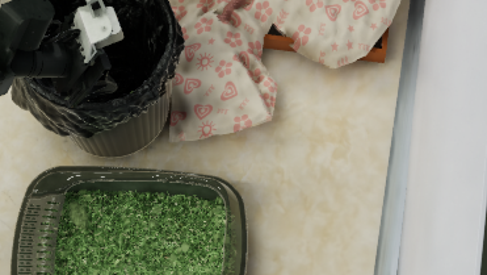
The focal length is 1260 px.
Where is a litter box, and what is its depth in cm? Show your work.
Position in the image: (61, 180)
Edges: (13, 243), (247, 260)
Size in the image = sqrt((247 - 13)^2 + (260 - 243)^2) = 235 px
Actual size ≈ 36.5 cm
Depth = focal length * actual size / size in the image = 1260 * 36.5 / 235 = 195.7 cm
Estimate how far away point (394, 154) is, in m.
2.10
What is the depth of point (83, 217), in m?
2.02
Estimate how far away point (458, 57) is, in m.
1.46
